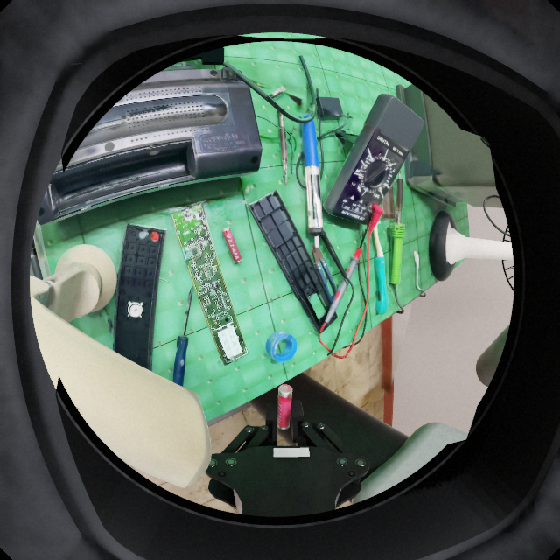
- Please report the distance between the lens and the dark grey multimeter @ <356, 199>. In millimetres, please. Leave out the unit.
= 344
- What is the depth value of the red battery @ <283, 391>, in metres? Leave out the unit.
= 0.171
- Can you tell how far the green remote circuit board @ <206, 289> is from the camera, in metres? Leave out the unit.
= 0.293
